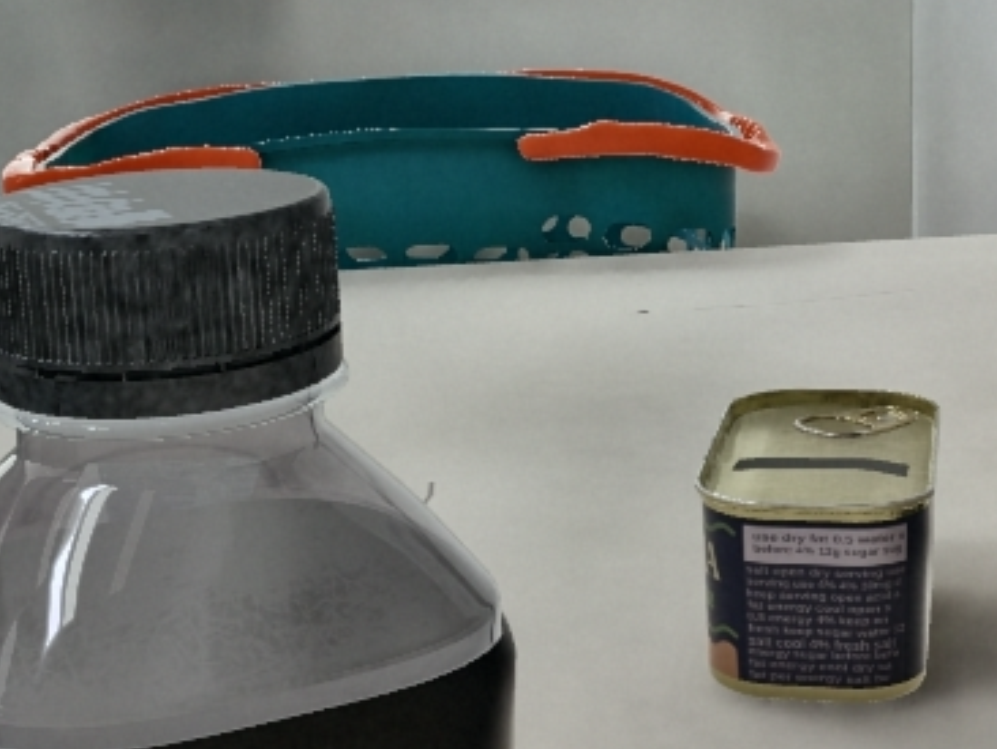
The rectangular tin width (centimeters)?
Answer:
roughly 5.3 centimeters
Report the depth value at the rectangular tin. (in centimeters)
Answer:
roughly 48.8 centimeters
